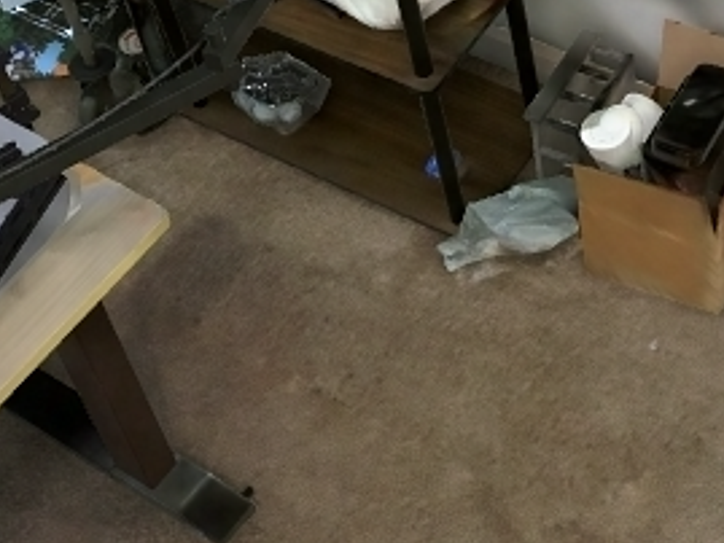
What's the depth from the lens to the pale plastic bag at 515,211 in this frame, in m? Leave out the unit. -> 3.02
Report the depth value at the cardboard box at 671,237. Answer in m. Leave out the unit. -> 2.84
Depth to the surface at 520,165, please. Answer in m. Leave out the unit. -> 3.13
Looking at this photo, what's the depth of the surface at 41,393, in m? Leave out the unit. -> 2.96
